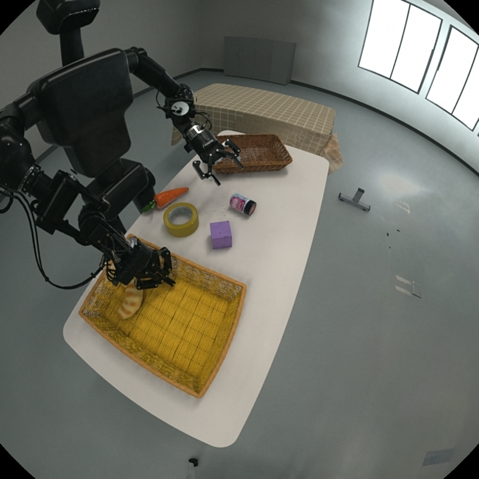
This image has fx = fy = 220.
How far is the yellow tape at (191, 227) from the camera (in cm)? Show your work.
Actual size ≈ 10.6 cm
Edges: (165, 224), (197, 215)
Size in pixels = √((197 − 165)² + (224 − 215)²) = 33 px
Distance from the camera = focal length × actual size / size in pixels = 220 × 10.6 / 33 = 70.7 cm
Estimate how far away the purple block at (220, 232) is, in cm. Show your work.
Actual size ≈ 7.9 cm
Edges: (219, 221), (223, 248)
Size in pixels = √((223 − 219)² + (248 − 221)²) = 27 px
Distance from the camera = focal length × actual size / size in pixels = 220 × 7.9 / 27 = 64.4 cm
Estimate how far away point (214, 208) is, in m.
0.747
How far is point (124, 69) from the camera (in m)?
0.453
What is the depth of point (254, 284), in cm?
59.2
